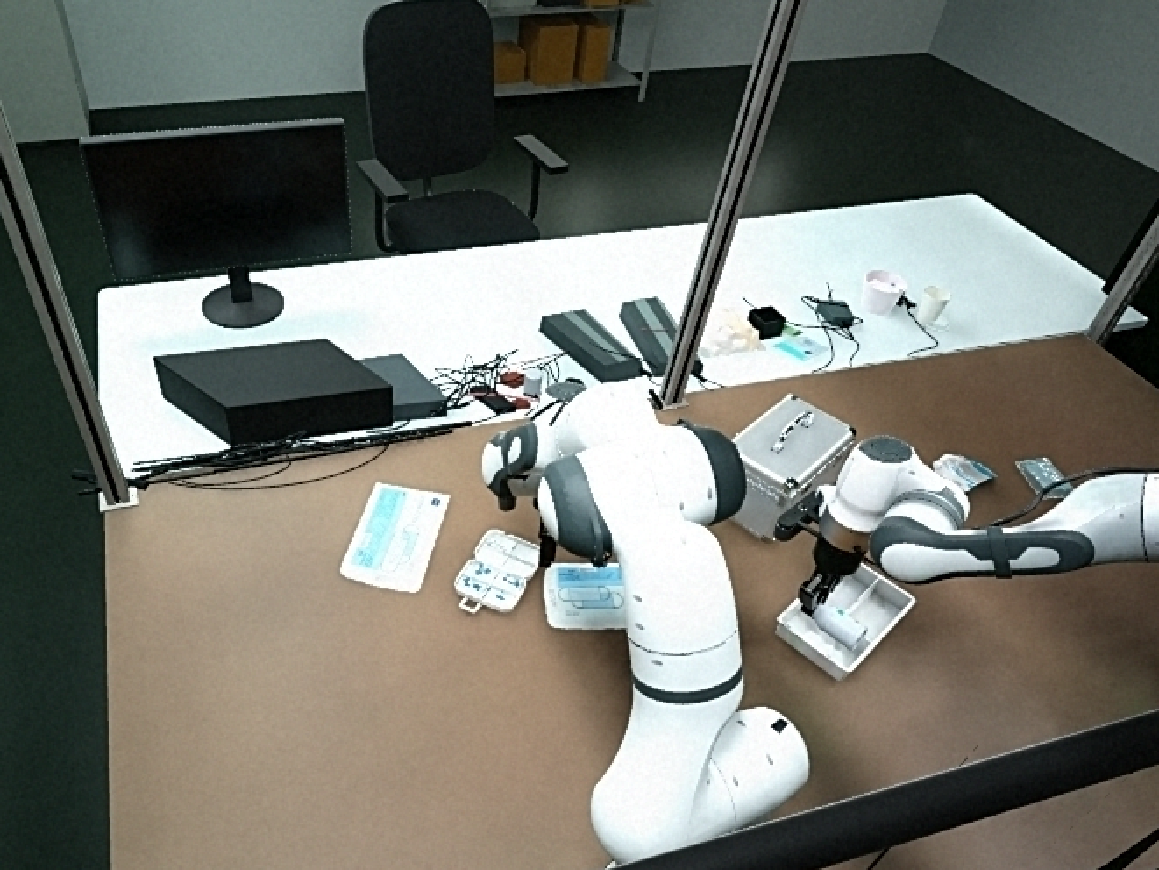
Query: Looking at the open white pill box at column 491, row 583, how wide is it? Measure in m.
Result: Width-wise, the open white pill box at column 491, row 583 comes in at 0.12 m.
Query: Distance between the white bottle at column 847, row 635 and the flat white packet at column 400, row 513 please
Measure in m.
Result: The distance from the white bottle at column 847, row 635 to the flat white packet at column 400, row 513 is 0.81 m.
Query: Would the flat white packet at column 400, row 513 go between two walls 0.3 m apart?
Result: yes
